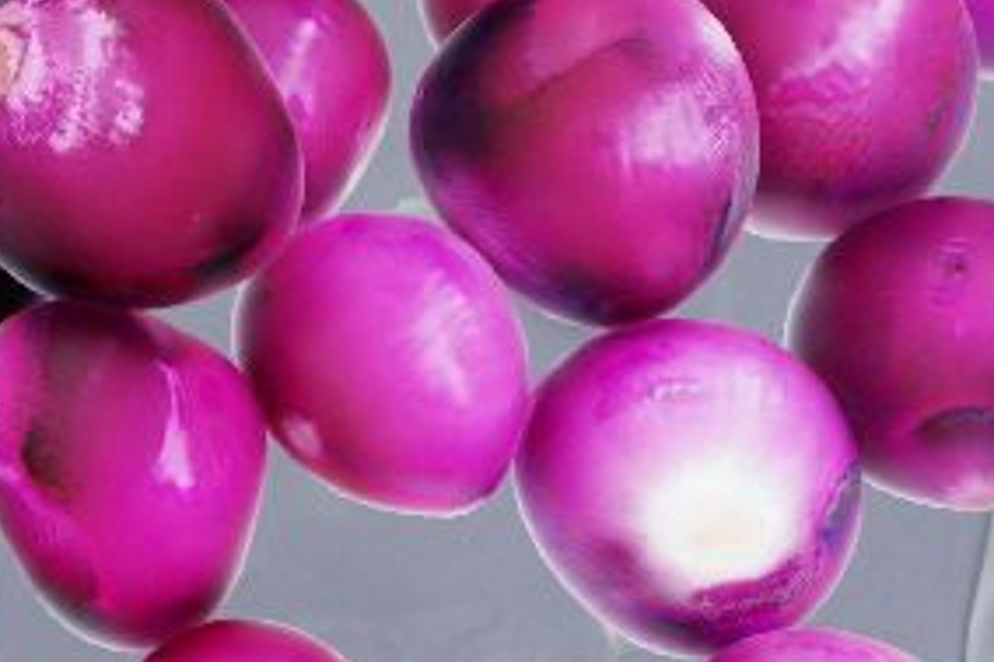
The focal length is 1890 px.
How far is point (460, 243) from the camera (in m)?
0.485
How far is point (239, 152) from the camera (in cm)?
43.4
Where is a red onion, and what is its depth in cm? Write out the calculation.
Location: (624, 75)
Edges: (472, 16), (720, 264)
Size in pixels = sqrt((720 - 472)**2 + (264 - 16)**2) = 351 px
True size ~ 8.9 cm
Depth = focal length * true size / size in pixels = 1890 * 8.9 / 351 = 47.9 cm
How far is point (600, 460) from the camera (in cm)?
47.4
